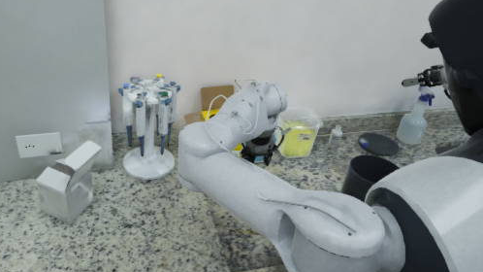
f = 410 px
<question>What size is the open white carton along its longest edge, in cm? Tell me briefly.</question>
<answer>Lengthwise, the open white carton comes in at around 21.7 cm.</answer>
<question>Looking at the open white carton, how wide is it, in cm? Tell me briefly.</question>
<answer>The span of the open white carton from edge to edge is 14.4 cm.</answer>
